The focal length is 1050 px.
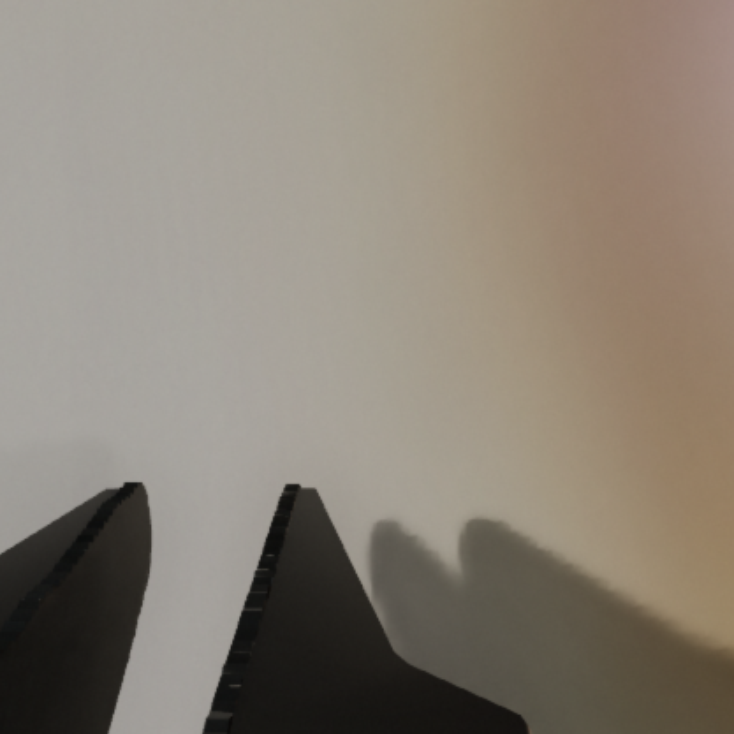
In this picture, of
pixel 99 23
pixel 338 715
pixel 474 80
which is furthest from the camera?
pixel 99 23

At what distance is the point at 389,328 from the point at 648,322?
0.03 meters

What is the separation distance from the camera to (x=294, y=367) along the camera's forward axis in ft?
0.36

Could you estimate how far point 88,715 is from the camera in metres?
0.06

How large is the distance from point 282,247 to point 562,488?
0.04m

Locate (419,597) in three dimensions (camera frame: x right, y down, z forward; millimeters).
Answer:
(5, 23, 104)

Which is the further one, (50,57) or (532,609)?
(50,57)

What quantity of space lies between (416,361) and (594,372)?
18 mm

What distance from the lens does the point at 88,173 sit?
4.84 inches

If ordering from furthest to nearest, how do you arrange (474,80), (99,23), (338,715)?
(99,23) > (474,80) > (338,715)

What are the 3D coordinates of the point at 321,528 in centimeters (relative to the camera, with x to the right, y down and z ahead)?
(-0.3, 1.0, 6.5)

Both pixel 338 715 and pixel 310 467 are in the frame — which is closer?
pixel 338 715

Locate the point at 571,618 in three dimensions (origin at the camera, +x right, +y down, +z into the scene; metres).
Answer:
(0.019, 0.023, 0.095)

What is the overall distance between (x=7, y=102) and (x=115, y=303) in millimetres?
29

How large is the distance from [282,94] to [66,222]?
0.03 meters

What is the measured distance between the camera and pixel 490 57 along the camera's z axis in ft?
0.32

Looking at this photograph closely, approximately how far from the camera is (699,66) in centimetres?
8.7

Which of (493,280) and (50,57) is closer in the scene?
(493,280)

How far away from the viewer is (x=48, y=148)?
0.13 m

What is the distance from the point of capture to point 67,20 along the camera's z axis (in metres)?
0.12

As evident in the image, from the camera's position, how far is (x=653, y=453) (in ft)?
0.30

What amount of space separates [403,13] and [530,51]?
1.4 centimetres

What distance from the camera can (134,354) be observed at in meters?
0.12
